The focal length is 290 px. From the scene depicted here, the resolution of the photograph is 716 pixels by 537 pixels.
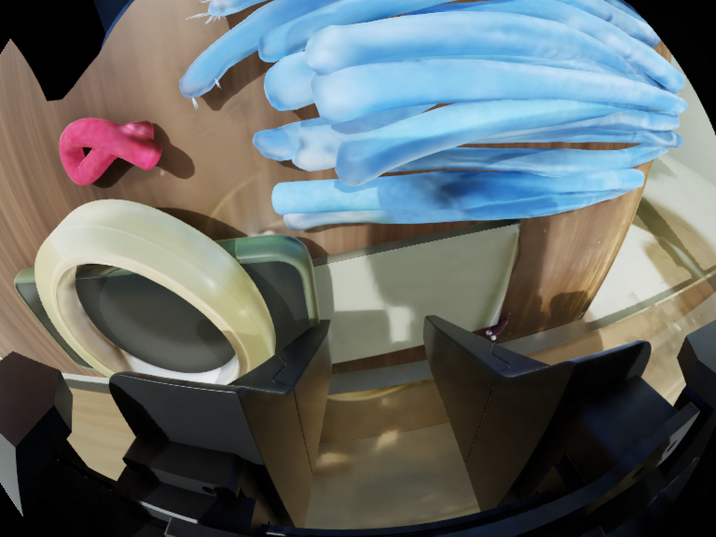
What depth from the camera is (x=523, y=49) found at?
0.134 ft

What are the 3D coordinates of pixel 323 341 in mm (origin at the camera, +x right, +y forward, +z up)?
(-11, 86, -23)

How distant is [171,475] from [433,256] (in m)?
0.097

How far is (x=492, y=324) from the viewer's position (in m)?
0.131

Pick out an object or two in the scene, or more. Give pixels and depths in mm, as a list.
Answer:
- blue pipe cleaner (353, 95): 42 mm

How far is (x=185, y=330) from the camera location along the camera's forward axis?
0.312 feet

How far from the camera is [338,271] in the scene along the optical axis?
9.8 centimetres

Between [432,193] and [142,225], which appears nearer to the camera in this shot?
[142,225]

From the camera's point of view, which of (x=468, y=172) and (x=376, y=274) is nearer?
(x=468, y=172)

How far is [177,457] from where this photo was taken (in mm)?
35

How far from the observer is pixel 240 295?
2.80 inches

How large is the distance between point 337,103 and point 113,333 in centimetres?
13.2

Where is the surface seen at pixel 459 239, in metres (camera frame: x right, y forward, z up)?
(0.035, 0.095, 0.010)

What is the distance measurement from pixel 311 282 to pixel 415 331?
0.198ft

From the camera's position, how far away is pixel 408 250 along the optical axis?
0.096 metres

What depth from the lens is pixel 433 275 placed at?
0.105 metres

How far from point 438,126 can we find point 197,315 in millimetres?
95

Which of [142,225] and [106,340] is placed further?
[106,340]
